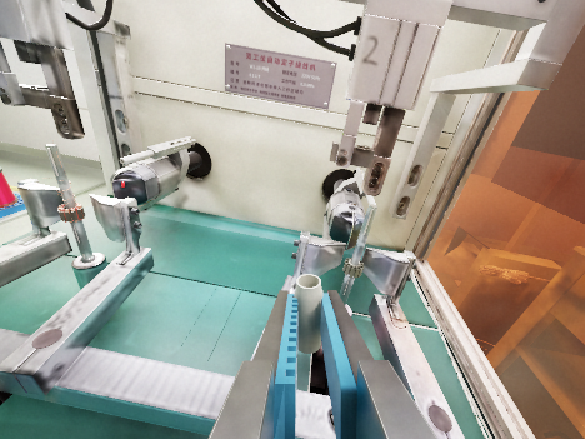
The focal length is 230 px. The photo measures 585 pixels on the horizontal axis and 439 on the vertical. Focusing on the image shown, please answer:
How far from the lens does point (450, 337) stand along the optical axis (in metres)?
0.288

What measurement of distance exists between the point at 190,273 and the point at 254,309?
110mm

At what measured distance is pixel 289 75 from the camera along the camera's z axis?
34.6 cm

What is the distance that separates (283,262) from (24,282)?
0.316 metres

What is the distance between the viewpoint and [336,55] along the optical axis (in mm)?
328

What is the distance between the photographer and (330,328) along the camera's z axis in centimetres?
6.5

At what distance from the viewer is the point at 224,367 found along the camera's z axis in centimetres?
23.1

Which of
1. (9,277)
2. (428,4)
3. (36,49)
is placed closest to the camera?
(428,4)

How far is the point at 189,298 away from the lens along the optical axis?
0.298 meters

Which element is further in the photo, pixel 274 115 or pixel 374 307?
pixel 274 115

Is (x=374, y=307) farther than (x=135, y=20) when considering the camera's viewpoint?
No

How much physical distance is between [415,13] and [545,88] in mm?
127

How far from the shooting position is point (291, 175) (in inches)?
16.31

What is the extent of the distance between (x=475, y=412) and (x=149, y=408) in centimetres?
28.5

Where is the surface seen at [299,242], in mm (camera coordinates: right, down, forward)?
(7, 22, 216)

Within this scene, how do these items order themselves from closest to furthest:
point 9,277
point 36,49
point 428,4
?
1. point 428,4
2. point 36,49
3. point 9,277

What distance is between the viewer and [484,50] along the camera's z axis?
0.987 ft

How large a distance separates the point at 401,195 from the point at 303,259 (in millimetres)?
240

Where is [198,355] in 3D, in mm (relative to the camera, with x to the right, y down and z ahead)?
(-94, 137, 238)

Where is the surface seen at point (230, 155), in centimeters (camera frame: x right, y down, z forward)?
(-10.6, -10.9, 41.4)

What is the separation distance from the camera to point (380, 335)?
0.219 metres

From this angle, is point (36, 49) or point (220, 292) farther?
point (220, 292)

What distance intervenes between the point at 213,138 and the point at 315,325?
0.390 metres
